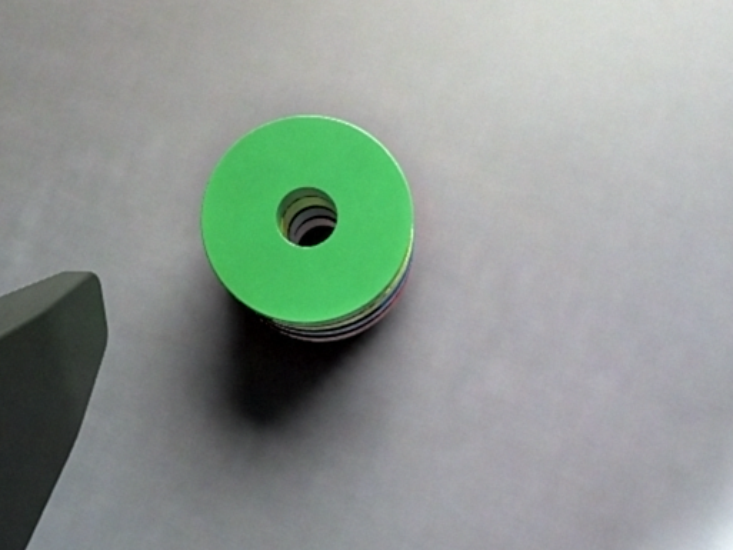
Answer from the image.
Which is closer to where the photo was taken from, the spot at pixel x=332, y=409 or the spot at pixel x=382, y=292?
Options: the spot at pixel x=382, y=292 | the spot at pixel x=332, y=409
the spot at pixel x=382, y=292
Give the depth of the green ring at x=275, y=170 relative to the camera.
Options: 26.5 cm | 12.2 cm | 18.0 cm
18.0 cm
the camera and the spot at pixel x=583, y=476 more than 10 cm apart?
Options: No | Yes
Yes
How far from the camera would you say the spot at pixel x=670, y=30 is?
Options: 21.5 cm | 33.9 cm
21.5 cm
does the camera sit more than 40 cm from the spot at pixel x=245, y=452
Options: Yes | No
No
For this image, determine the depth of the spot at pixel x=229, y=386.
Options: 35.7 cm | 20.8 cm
20.8 cm
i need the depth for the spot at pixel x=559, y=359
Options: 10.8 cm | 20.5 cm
20.5 cm
